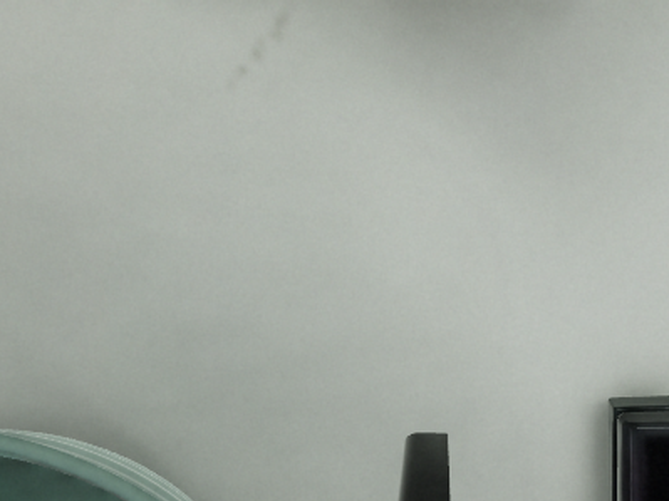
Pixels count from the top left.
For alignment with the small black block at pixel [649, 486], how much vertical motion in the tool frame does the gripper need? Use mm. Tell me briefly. Estimate: 56 mm down.
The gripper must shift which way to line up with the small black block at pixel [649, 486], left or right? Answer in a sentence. Pretty sure it's right.
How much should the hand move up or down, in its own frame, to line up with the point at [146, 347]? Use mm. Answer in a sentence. Move 23 mm down.
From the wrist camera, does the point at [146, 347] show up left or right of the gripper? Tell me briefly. Going by the photo, left.
